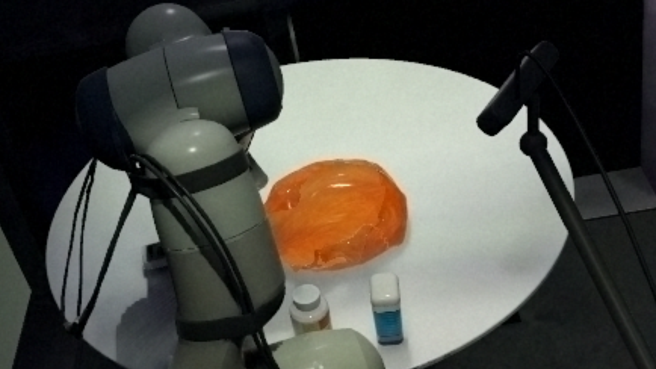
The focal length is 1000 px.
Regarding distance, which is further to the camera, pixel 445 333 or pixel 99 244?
pixel 99 244

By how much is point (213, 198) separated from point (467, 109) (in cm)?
102.5

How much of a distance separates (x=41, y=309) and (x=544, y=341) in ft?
5.184

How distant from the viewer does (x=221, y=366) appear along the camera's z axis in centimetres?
97.0

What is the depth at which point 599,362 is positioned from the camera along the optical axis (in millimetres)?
2676

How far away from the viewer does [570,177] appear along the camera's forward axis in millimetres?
1685

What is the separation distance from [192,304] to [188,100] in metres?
0.202

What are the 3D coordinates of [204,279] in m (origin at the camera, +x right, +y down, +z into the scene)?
(-0.118, 0.090, 0.953)

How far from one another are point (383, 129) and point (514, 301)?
1.665ft

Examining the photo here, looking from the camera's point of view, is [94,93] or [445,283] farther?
[445,283]

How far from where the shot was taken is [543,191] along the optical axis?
166.6cm

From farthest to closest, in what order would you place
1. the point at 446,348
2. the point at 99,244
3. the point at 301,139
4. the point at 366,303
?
the point at 301,139, the point at 99,244, the point at 366,303, the point at 446,348

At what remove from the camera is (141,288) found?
160.6cm

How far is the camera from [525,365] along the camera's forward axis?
2.707 meters

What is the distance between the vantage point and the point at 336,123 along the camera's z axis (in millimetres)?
1909

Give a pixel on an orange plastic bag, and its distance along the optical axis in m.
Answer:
[333, 227], 1.662 m

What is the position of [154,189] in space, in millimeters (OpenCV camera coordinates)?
(-164, 5, 945)

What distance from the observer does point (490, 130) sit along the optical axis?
1.168 metres
